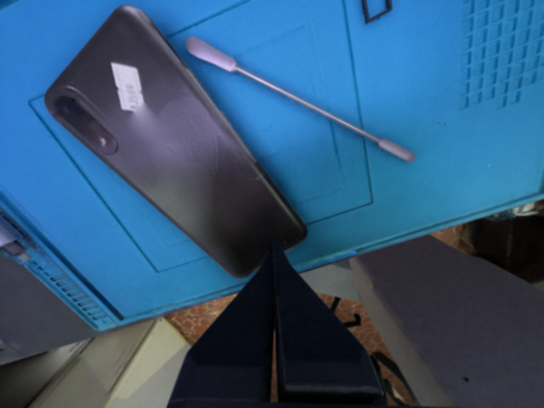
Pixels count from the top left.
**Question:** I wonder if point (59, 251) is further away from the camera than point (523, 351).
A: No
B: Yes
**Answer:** A

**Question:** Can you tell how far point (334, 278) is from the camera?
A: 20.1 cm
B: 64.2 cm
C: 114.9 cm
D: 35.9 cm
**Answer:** B

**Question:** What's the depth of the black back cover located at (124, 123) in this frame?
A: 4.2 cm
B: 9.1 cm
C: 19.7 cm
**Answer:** B

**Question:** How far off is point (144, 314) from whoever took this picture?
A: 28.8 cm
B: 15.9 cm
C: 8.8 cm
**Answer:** B

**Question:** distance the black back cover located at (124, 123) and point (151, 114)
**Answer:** 1.6 cm

